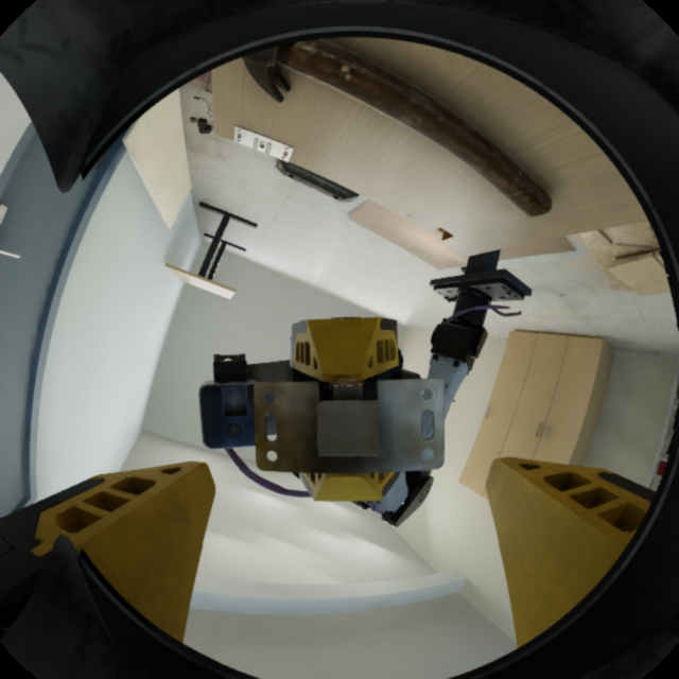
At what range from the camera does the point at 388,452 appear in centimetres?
11.4

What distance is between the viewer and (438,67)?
0.15 m

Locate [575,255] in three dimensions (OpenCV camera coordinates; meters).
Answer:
(1.338, -0.478, 1.383)

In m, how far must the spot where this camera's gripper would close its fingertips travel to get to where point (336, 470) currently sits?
0.02

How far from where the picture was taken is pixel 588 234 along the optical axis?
1097 mm

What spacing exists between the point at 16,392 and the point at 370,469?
1443 mm

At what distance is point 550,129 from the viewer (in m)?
0.16

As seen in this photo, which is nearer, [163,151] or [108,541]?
[108,541]

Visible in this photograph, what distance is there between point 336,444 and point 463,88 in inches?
9.29

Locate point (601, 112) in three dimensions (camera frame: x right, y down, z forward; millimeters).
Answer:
(13, -11, 9)

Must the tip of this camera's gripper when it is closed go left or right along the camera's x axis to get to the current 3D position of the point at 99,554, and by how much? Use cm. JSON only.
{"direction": "left", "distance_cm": 5.2}

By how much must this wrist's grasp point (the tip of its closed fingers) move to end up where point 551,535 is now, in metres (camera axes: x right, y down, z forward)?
(0.046, 0.001, -0.040)

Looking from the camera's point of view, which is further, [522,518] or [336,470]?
[336,470]

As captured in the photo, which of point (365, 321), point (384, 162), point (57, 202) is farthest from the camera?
point (57, 202)

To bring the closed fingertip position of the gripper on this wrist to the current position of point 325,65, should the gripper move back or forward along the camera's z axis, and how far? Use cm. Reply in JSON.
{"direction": "forward", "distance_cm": 6.4}

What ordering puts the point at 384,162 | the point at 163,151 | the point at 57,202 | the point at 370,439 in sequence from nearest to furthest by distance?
the point at 370,439
the point at 384,162
the point at 57,202
the point at 163,151

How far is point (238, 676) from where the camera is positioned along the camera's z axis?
8 millimetres

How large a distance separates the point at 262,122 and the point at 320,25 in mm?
347

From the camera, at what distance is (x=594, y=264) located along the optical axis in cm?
135.5

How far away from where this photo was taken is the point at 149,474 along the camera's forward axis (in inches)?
2.91

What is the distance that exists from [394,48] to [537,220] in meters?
0.23

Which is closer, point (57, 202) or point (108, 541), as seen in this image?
point (108, 541)

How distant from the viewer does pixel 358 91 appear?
0.574 ft

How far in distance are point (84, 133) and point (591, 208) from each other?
0.34m

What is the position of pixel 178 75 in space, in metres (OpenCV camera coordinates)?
(-0.008, -0.013, 0.010)

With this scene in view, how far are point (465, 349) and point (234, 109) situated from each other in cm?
47.2

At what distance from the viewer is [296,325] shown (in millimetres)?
166
